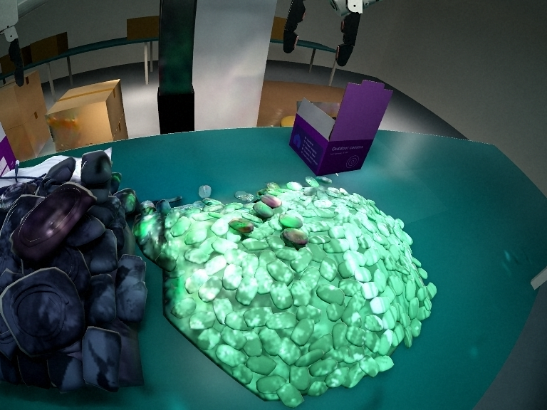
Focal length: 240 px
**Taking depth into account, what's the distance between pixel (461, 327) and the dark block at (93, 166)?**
The estimated distance from the dark block at (93, 166) to pixel (461, 327) is 786 millimeters.

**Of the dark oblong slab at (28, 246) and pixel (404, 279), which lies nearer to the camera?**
Checking the dark oblong slab at (28, 246) against pixel (404, 279), the one with less depth is the dark oblong slab at (28, 246).

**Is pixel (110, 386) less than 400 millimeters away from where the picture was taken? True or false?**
True

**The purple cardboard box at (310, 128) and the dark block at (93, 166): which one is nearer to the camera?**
Looking at the purple cardboard box at (310, 128) and the dark block at (93, 166), the camera sits closer to the dark block.

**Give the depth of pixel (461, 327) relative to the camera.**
Measured from the camera, pixel (461, 327) is 375 millimeters away.

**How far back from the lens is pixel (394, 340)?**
Along the camera's viewing axis, pixel (394, 340) is 329 millimeters out.

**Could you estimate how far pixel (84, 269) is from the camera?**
From the lens, pixel (84, 269) is about 222 millimeters away.

